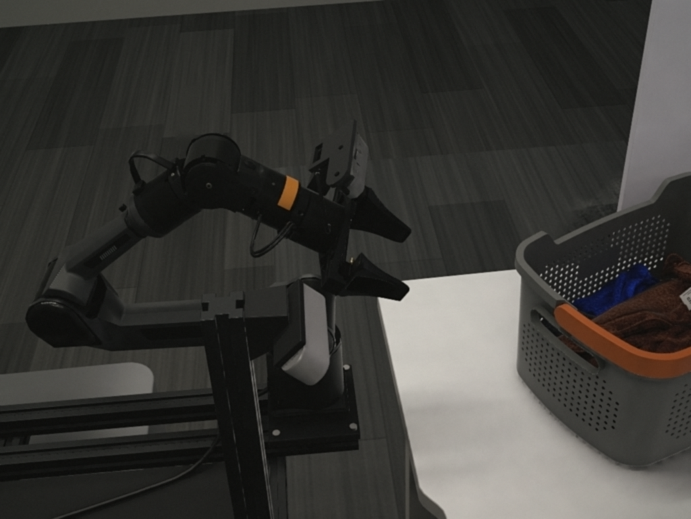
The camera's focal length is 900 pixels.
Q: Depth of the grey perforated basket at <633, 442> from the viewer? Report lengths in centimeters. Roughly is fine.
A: around 104 centimetres
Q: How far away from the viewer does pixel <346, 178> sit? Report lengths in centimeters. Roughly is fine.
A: around 89 centimetres
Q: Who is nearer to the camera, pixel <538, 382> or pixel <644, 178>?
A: pixel <538, 382>
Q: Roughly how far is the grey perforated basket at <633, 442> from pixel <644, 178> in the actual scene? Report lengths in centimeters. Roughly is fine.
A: around 55 centimetres
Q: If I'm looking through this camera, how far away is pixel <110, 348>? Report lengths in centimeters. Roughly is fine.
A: around 106 centimetres
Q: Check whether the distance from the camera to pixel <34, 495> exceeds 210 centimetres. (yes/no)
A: no
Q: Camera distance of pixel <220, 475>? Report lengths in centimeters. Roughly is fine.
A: around 109 centimetres
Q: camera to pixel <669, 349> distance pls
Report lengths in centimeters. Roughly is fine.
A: around 109 centimetres
